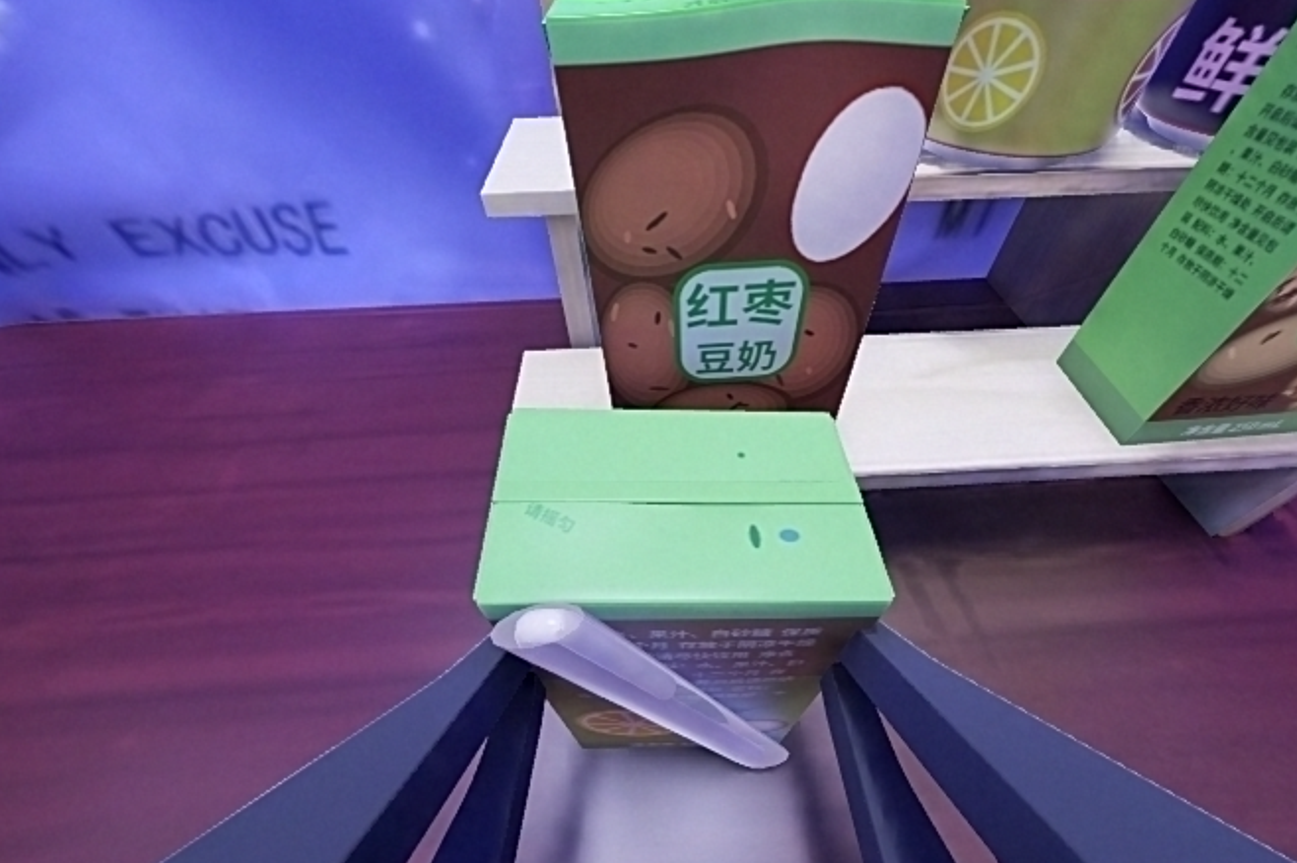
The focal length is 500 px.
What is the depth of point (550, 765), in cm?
15.4
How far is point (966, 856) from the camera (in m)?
0.138
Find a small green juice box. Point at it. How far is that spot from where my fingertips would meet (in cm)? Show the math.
Where the fingertips would meet: at (680, 619), depth ~ 11.1 cm
Small green juice box: at (677, 529), depth ~ 8.4 cm
Ahead = object depth - fingertip depth = 8.4 - 11.1 = -2.7 cm
Right of the fingertips ~ -0.1 cm
Down from the fingertips ~ -2.2 cm
Distance = sqrt(ahead**2 + right**2 + down**2) = sqrt((-2.7)**2 + (-0.1)**2 + (-2.2)**2) = 3.5 cm
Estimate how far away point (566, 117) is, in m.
0.081
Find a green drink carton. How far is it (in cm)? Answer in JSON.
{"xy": [781, 142], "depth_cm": 8.7}
